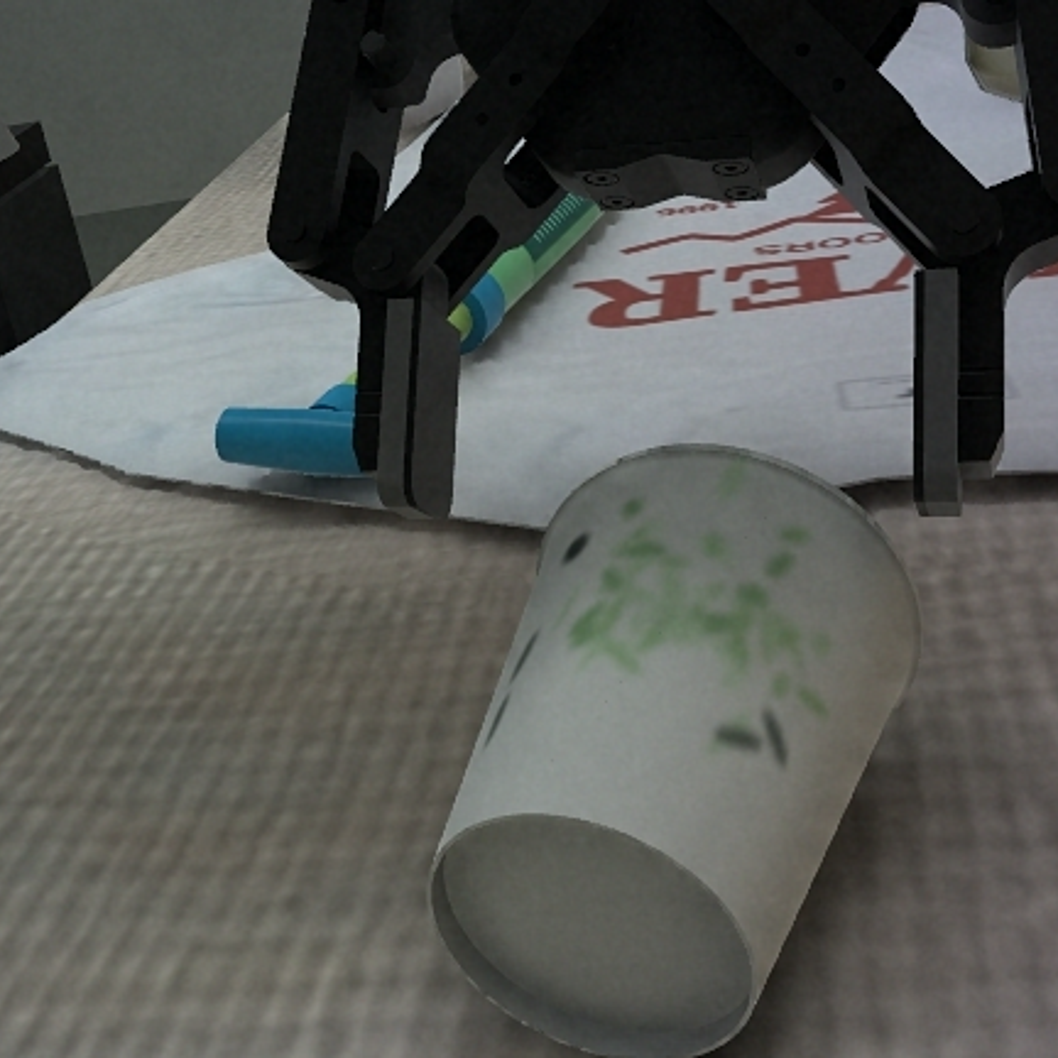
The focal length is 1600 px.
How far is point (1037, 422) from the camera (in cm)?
40.8
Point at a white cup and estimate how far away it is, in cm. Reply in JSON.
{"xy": [660, 711], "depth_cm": 23.4}
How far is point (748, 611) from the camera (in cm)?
25.1
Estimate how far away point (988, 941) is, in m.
0.259
